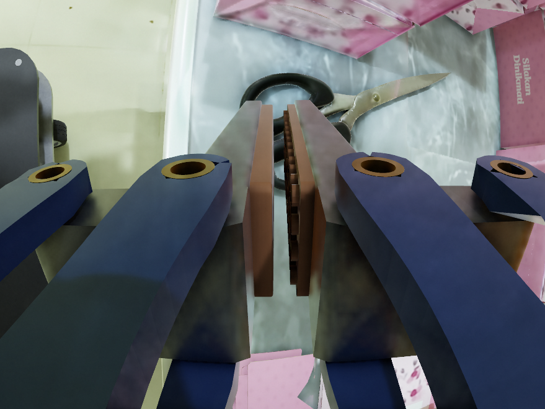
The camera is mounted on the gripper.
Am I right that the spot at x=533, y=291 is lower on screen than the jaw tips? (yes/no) yes
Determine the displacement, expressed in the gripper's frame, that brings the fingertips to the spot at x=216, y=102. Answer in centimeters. left 3.9 cm / down 1.9 cm / forward 14.5 cm
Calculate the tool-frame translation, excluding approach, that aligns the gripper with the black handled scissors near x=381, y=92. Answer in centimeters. right 8.4 cm / down 1.4 cm
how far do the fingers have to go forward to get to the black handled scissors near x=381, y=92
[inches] 7.3 in
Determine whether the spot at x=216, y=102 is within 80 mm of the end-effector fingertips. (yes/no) no
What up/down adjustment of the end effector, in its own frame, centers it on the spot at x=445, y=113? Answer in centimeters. down 3.2 cm
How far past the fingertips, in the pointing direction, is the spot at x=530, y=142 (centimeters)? 19.2 cm
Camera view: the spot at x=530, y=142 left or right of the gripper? right
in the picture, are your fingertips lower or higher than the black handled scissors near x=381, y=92 lower
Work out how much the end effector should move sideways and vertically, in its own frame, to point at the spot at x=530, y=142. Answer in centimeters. right 24.9 cm / down 4.5 cm
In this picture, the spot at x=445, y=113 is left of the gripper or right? right
